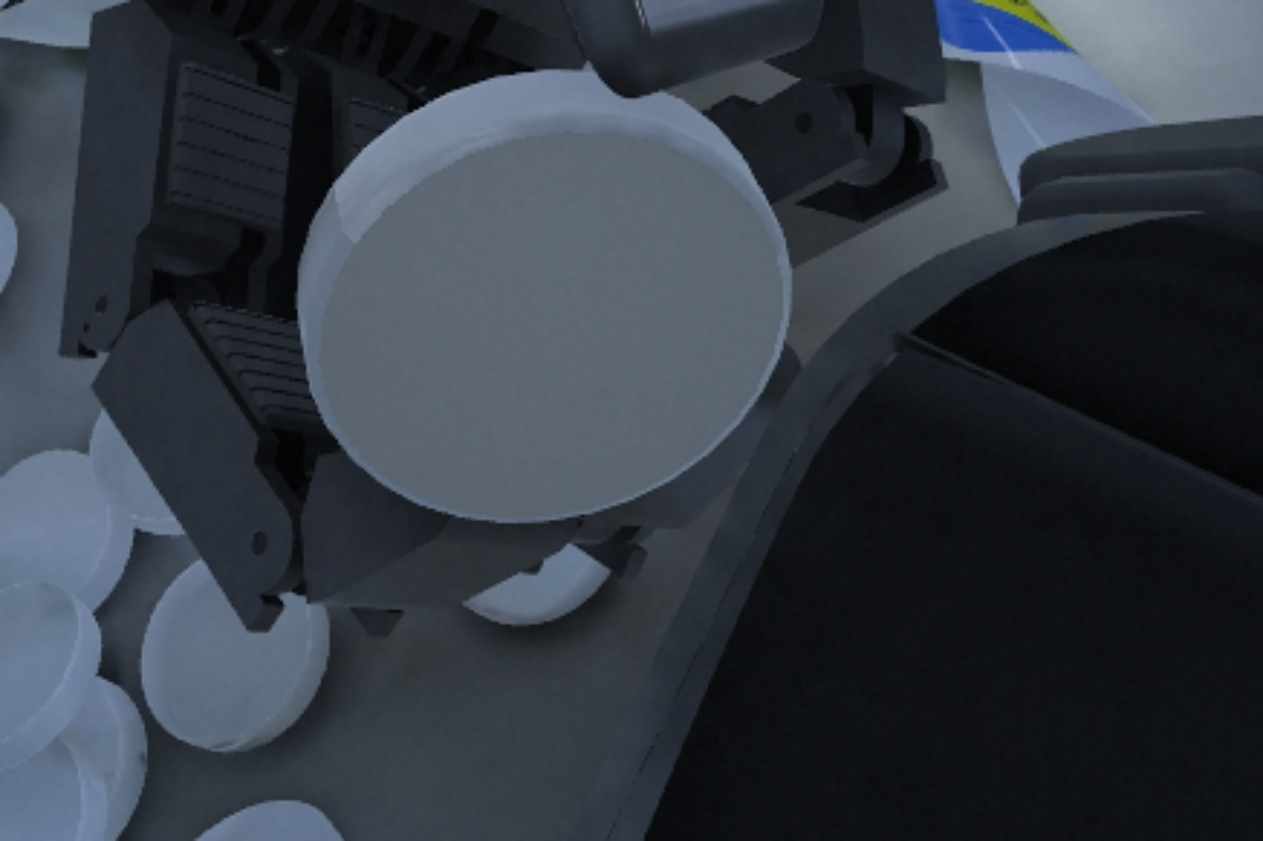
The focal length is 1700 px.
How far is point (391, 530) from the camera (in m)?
0.201
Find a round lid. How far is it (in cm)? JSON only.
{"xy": [21, 683], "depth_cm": 44.9}
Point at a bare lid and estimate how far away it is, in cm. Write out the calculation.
Pixel: (582, 313)
Opposite edges: (318, 407), (759, 186)
Apparent span = √((759 − 318)² + (407 − 186)²) = 493 px
Physical span ≈ 5.0 cm
Depth = focal length × physical span / apparent span = 1700 × 5.0 / 493 = 17.2 cm
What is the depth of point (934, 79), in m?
0.249
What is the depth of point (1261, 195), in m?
0.094
